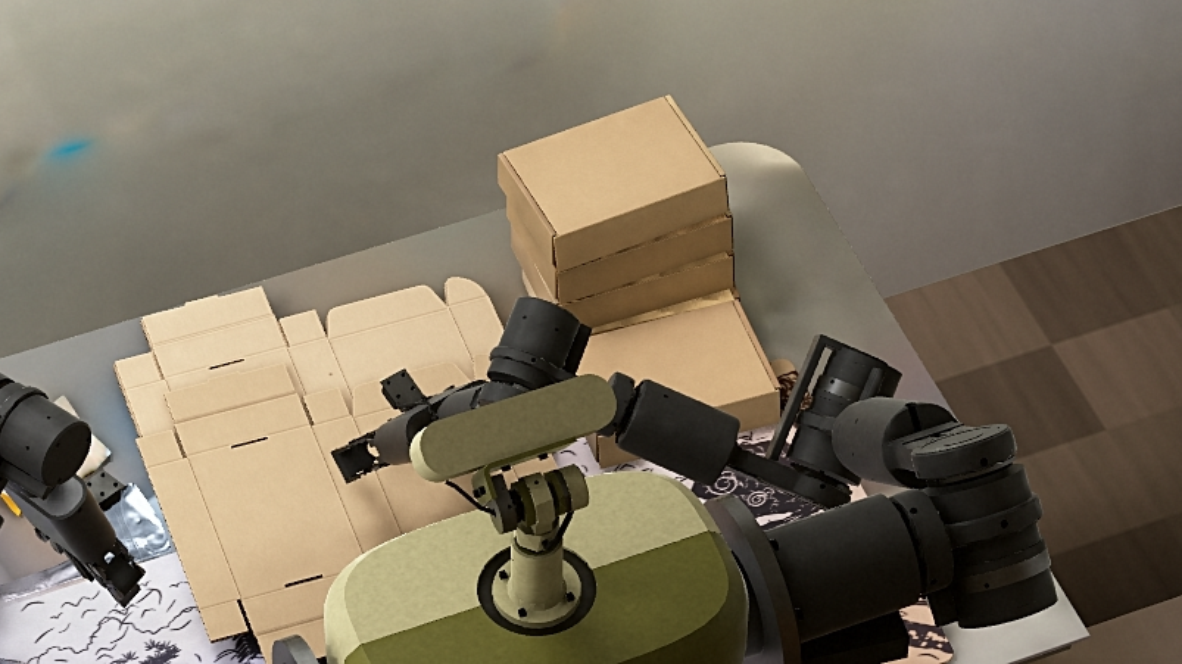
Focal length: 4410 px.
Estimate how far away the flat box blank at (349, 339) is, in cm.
428.1
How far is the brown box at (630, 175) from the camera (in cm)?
430.0
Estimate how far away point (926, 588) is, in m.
3.53
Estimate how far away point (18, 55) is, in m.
4.47
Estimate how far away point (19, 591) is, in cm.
408.3
